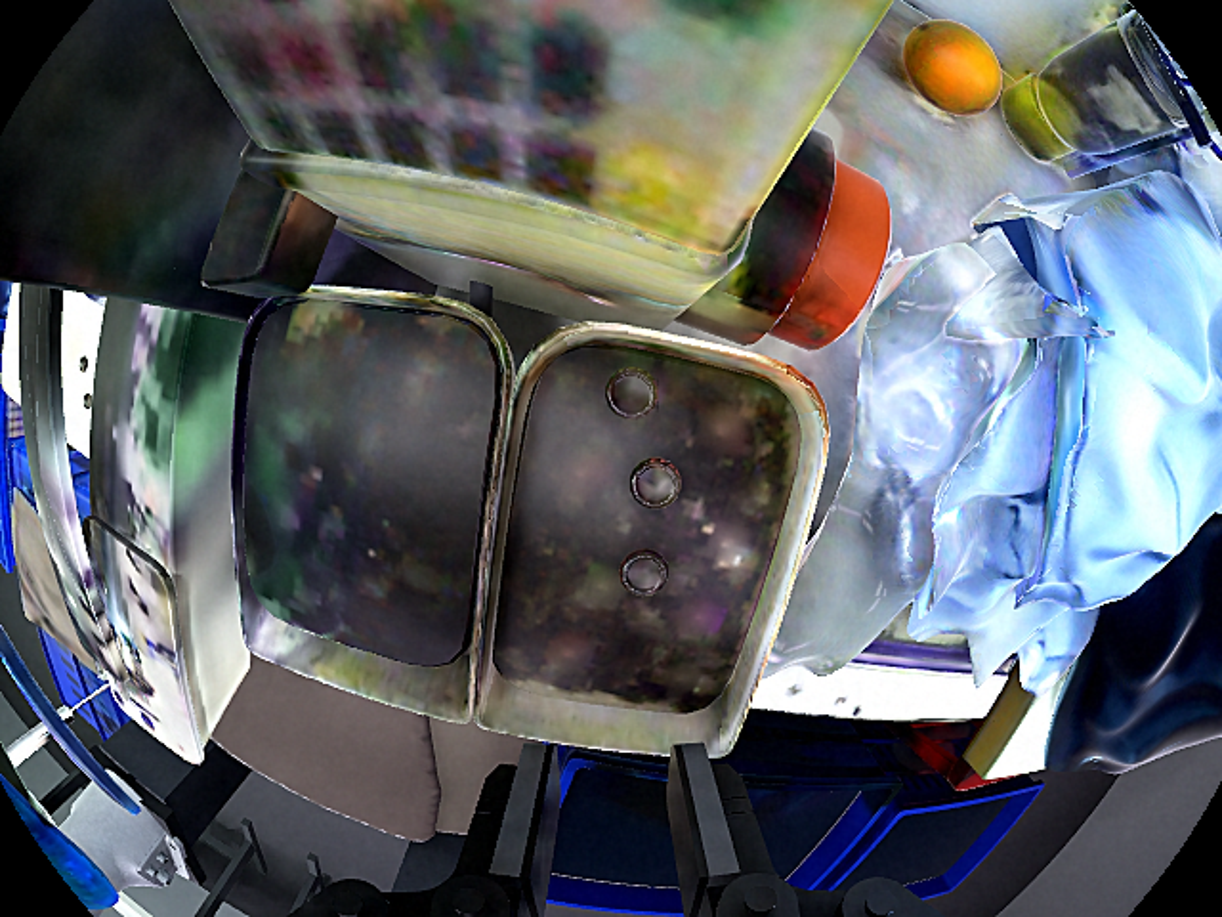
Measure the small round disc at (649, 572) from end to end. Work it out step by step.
Physical size ≈ 1.4 cm
Opposite edges: (618, 572), (667, 572)
Size in the image = 667 - 618 = 49 px
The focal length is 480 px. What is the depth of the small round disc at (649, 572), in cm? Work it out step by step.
Distance from the camera = focal length * physical size / size in the image = 480 * 1.4 / 49 = 13.7 cm
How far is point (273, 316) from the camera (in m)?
0.11
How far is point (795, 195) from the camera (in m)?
0.11
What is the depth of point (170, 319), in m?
0.10
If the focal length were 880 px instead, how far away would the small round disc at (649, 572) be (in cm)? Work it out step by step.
Distance from the camera = focal length * physical size / size in the image = 880 * 1.4 / 49 = 25.1 cm
